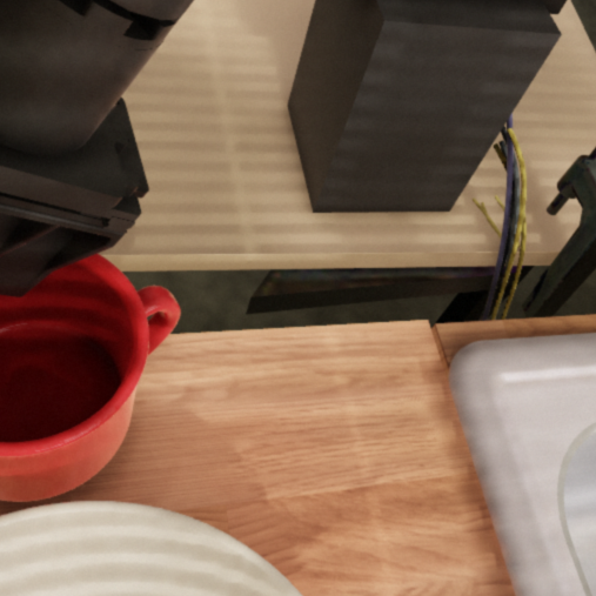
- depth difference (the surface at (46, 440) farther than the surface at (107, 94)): 4.5 centimetres.
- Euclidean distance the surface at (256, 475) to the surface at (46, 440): 13.1 centimetres.
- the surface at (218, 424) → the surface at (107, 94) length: 20.3 centimetres.
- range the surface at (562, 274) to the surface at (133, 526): 51.2 centimetres.
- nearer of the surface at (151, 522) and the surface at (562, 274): The surface at (151, 522).
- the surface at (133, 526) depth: 25.1 centimetres.
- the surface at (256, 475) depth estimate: 34.7 centimetres.
